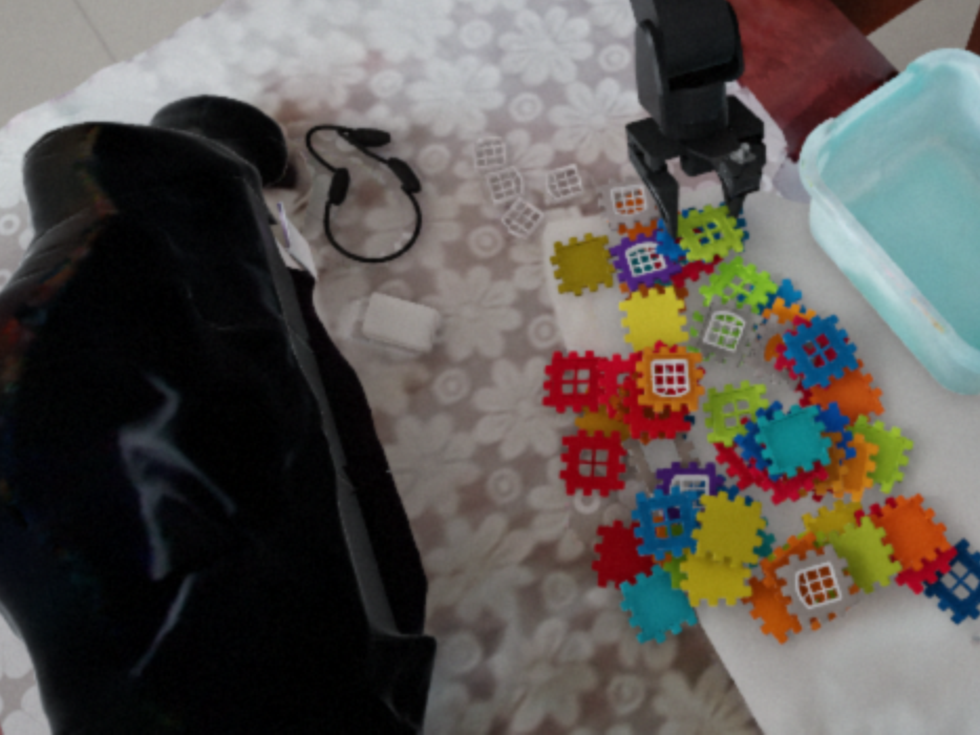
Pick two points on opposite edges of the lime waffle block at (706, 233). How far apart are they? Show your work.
Real span ≈ 5.5 cm
Edge pixels: (680, 243), (736, 224)
Apparent span = √((736 − 680)² + (243 − 224)²) = 59 px
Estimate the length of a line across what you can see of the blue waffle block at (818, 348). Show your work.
Real span ≈ 5.5 cm
Edge pixels: (803, 323), (837, 379)
Apparent span = √((837 − 803)² + (379 − 323)²) = 66 px
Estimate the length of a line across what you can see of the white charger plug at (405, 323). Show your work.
Real span ≈ 6.5 cm
Edge pixels: (365, 312), (434, 331)
Apparent span = √((434 − 365)² + (331 − 312)²) = 72 px
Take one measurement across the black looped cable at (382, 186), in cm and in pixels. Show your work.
Real span ≈ 8.4 cm
Edge pixels: (329, 198), (419, 179)
Apparent span = √((419 − 329)² + (198 − 179)²) = 92 px
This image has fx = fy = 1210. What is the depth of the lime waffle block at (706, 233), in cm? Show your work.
Distance = focal length × real span / apparent span = 1210 × 5.5 / 59 = 112.8 cm
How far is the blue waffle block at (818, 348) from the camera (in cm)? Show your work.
Distance = focal length × real span / apparent span = 1210 × 5.5 / 66 = 100.8 cm
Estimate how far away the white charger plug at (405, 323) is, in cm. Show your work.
Distance = focal length × real span / apparent span = 1210 × 6.5 / 72 = 109.2 cm
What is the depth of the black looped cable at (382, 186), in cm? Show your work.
Distance = focal length × real span / apparent span = 1210 × 8.4 / 92 = 110.5 cm
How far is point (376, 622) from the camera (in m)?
0.84
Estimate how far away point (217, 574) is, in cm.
78.0
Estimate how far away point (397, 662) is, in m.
0.85
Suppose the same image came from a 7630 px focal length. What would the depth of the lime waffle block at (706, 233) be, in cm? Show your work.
Distance = focal length × real span / apparent span = 7630 × 5.5 / 59 = 711.3 cm
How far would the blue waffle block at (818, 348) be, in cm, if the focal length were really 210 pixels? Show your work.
Distance = focal length × real span / apparent span = 210 × 5.5 / 66 = 17.5 cm
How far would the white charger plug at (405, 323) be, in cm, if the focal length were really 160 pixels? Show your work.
Distance = focal length × real span / apparent span = 160 × 6.5 / 72 = 14.4 cm
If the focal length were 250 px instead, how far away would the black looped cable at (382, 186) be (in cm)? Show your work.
Distance = focal length × real span / apparent span = 250 × 8.4 / 92 = 22.8 cm
